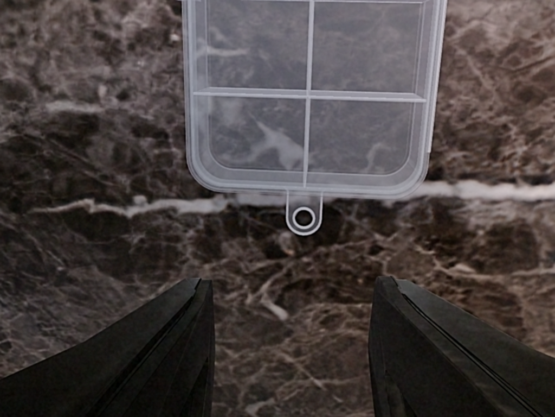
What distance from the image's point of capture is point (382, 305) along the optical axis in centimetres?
8.2

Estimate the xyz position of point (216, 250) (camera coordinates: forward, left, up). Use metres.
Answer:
(0.178, 0.020, -0.014)

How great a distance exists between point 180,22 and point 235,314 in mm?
96

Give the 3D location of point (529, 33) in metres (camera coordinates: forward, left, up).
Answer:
(0.150, -0.071, 0.049)

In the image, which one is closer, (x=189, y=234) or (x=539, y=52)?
(x=539, y=52)

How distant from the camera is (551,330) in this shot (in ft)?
0.578

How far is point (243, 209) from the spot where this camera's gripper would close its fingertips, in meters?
0.086

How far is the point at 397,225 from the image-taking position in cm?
17.0

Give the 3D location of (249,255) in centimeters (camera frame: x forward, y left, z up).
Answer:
(17.7, 0.9, -1.6)

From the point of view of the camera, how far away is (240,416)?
0.197m

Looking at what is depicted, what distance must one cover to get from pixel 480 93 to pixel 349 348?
93 mm

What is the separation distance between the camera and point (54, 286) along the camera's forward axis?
7.38 inches

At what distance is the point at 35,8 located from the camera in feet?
0.523

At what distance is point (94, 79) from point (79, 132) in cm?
1.8

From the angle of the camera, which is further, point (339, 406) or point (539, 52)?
point (339, 406)

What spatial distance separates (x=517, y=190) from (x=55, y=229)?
0.494 ft

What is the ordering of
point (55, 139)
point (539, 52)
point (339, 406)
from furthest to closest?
point (339, 406), point (55, 139), point (539, 52)

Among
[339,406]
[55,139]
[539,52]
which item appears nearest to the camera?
[539,52]

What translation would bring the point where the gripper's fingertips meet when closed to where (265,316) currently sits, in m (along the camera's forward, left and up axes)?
(0.094, 0.007, -0.019)

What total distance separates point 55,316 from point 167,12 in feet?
0.369

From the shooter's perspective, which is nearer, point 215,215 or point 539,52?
point 539,52

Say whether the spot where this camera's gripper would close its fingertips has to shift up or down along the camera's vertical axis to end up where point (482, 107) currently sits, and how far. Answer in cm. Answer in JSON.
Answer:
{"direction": "up", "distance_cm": 4.8}

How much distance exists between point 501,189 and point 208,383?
11.7 centimetres

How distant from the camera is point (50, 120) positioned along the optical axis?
170mm

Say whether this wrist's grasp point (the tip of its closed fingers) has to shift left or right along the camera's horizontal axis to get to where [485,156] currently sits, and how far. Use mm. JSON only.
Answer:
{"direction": "right", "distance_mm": 60}

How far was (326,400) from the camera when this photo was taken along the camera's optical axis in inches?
7.55

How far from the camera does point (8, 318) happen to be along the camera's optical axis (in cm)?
19.3
